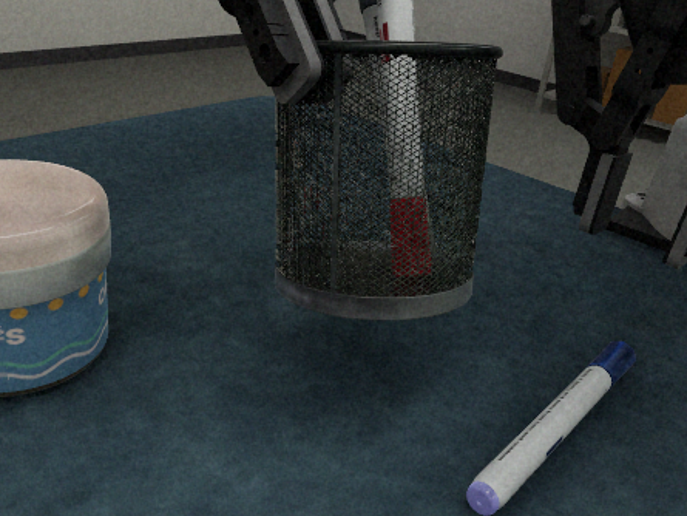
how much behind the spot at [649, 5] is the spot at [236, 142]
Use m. approx. 0.339 metres
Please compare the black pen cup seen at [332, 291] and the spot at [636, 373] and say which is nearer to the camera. the black pen cup seen at [332, 291]
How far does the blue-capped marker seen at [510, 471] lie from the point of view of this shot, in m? approx. 0.263 metres
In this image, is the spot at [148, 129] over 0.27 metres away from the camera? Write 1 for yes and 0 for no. 1
